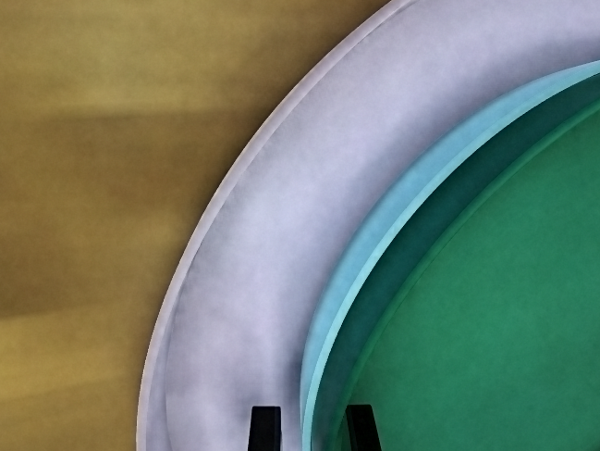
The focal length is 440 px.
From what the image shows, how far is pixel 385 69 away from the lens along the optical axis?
9.8 cm

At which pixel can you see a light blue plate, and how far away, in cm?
[456, 145], 9.8 cm

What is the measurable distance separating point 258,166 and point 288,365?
0.059 meters

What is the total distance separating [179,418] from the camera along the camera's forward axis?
0.384 ft

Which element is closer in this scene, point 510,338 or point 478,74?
point 478,74

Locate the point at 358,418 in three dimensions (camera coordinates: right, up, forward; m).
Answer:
(0.014, -0.046, 0.108)

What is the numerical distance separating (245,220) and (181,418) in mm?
57

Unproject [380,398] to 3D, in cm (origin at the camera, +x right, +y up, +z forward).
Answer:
(2.3, -4.9, 12.8)

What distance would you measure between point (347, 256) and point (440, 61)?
51mm

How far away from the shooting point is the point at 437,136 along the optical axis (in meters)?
0.112

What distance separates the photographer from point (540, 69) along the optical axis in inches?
4.56

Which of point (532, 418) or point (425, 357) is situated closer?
point (425, 357)

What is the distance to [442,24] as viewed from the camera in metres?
0.099

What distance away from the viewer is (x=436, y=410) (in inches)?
5.49

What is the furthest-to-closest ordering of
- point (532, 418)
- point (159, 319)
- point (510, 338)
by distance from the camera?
point (532, 418) → point (510, 338) → point (159, 319)

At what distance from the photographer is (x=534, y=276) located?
0.423ft

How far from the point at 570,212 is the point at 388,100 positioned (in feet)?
0.208

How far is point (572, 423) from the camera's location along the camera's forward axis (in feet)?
0.576
